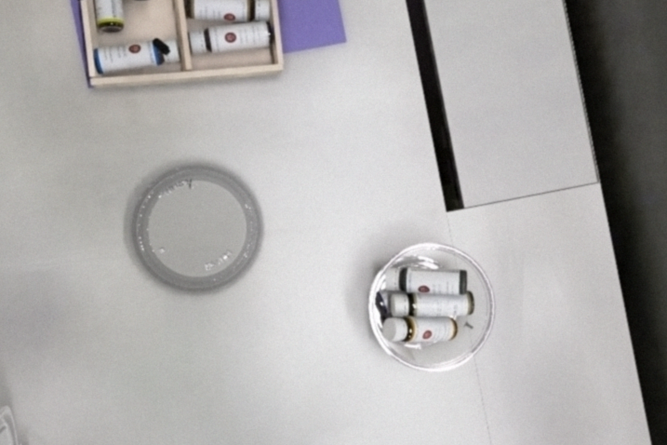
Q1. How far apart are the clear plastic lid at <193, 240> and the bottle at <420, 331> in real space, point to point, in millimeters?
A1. 236

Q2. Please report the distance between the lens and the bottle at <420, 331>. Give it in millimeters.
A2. 666

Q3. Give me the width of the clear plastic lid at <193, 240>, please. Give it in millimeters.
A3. 135

